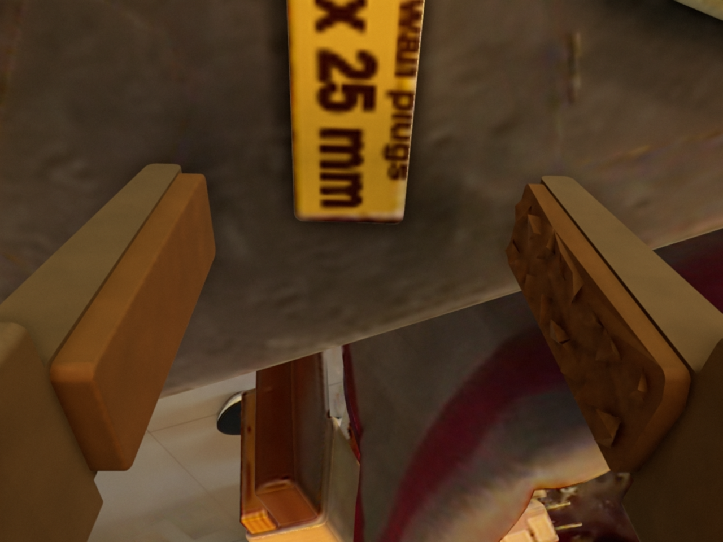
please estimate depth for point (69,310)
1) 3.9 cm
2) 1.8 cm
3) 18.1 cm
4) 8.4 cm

1

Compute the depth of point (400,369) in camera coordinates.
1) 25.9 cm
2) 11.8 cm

1

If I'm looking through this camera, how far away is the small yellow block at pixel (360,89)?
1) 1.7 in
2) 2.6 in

2

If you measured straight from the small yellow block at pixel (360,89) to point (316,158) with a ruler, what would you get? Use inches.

0.5 in.

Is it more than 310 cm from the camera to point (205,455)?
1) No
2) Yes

1

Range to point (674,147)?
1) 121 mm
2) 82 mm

2

